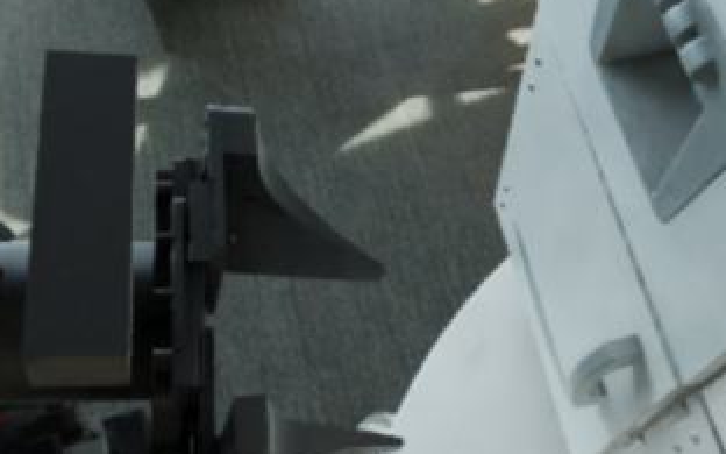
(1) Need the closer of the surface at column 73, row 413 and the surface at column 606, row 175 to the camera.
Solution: the surface at column 606, row 175
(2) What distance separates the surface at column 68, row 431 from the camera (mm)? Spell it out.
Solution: eight hundred three millimetres
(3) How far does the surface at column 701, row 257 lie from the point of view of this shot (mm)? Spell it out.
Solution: four hundred six millimetres
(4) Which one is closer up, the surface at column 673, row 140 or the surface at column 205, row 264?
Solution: the surface at column 205, row 264
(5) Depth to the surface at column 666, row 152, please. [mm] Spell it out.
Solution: four hundred fifty-two millimetres
